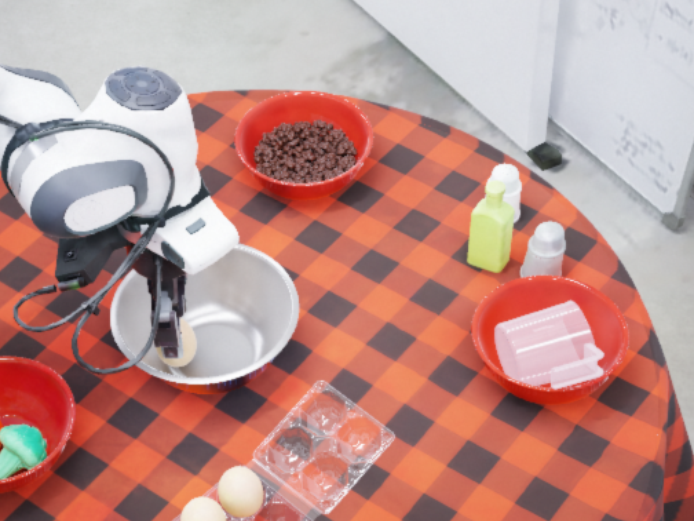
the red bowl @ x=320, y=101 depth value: 2.02 m.
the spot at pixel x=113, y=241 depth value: 1.64 m.
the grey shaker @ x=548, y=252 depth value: 1.84 m.
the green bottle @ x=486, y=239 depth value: 1.86 m.
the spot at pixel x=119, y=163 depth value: 1.52 m.
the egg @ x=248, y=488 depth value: 1.63 m.
